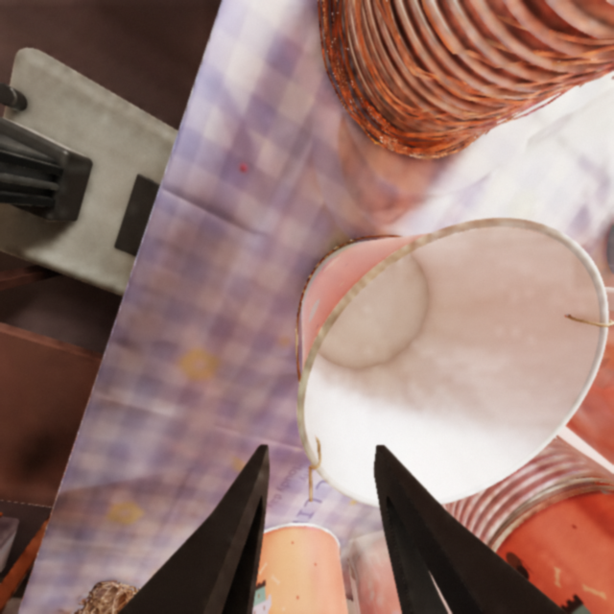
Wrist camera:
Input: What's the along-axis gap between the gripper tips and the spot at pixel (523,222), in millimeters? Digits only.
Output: 34
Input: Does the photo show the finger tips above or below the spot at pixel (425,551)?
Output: above
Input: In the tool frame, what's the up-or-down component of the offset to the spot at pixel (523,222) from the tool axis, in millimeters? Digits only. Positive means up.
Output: +84
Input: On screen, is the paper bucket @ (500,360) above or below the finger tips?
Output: above
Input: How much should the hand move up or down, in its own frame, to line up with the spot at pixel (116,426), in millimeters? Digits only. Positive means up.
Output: -109
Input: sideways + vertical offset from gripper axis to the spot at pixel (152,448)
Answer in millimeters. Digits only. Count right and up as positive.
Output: -170, -143
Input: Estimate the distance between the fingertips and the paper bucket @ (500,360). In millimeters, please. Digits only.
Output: 165
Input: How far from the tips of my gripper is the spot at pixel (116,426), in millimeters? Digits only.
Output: 258
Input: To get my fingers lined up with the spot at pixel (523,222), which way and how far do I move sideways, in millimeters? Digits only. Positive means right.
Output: +81
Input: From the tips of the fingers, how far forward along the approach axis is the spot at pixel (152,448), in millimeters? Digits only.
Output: 131
